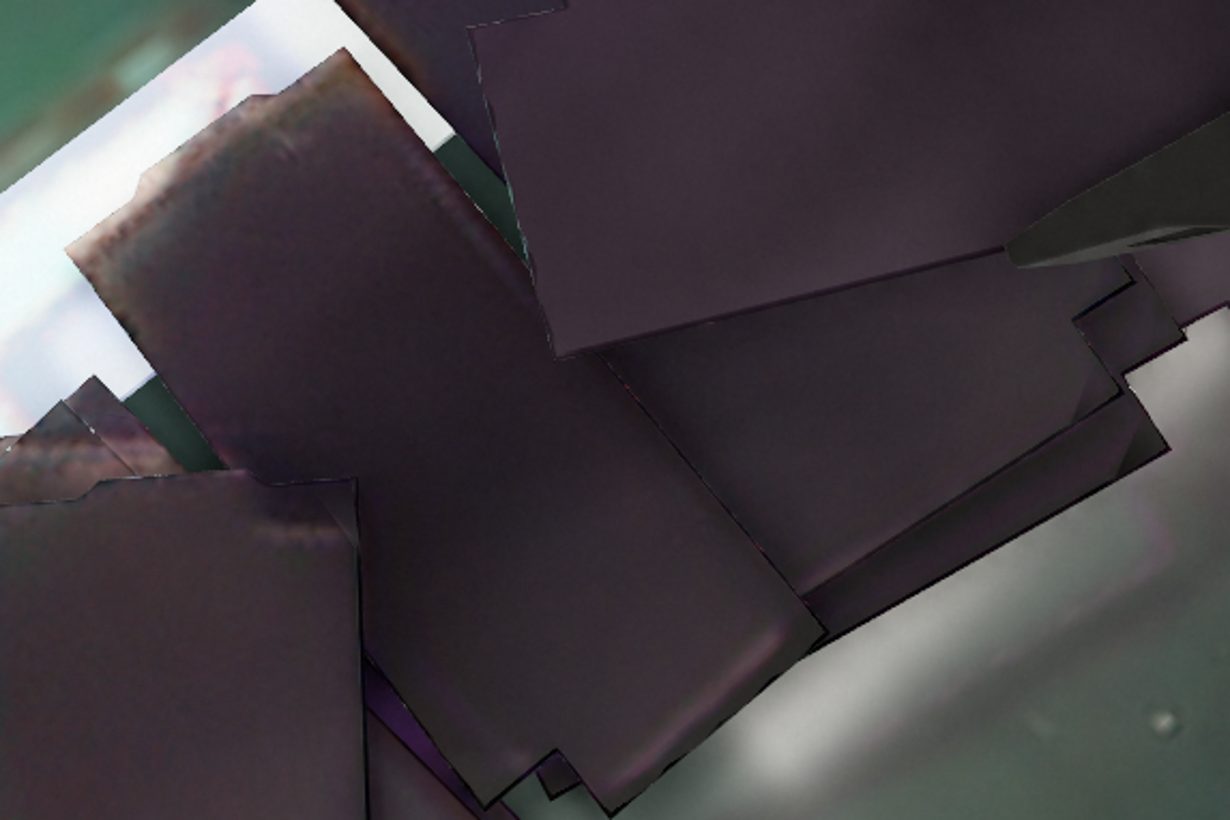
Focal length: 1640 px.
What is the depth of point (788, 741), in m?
0.283
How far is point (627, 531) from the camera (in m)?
0.283
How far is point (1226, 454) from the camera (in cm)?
30.0
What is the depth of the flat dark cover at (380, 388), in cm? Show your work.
Physical span: about 14.2 cm
Endpoints: (179, 146), (686, 757)
Span in the image = sqrt((686 - 179)^2 + (757 - 146)^2) = 794 px
Distance from the camera = focal length * physical span / span in the image = 1640 * 14.2 / 794 = 29.3 cm
